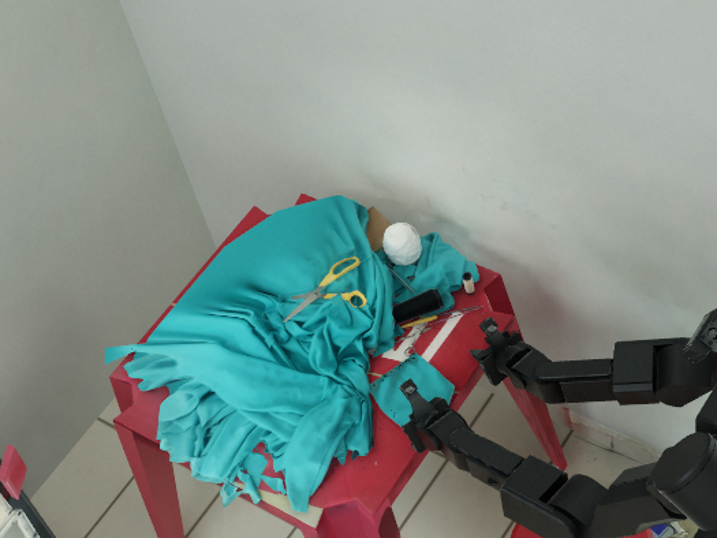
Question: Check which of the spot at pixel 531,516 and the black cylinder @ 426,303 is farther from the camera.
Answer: the black cylinder @ 426,303

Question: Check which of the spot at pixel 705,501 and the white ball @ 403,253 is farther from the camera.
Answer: the white ball @ 403,253

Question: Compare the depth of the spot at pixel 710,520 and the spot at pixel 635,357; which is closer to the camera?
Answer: the spot at pixel 710,520

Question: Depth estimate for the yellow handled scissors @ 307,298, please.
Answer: 3.25 metres

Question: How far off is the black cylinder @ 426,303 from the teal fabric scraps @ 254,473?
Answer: 0.50 metres

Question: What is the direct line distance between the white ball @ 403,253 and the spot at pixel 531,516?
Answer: 0.76 metres

